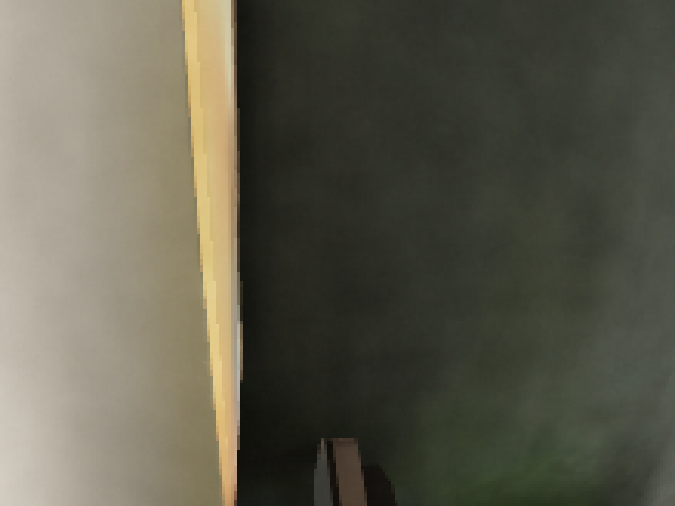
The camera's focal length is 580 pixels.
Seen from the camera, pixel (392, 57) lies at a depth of 10.1 cm.
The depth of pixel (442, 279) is 11.9 cm.
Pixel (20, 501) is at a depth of 7.4 cm.
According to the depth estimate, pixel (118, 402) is 7.0 cm from the camera.
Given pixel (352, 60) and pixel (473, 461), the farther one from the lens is pixel (473, 461).
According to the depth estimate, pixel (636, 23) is 10.3 cm from the camera.
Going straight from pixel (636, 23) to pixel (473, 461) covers 10.8 cm.
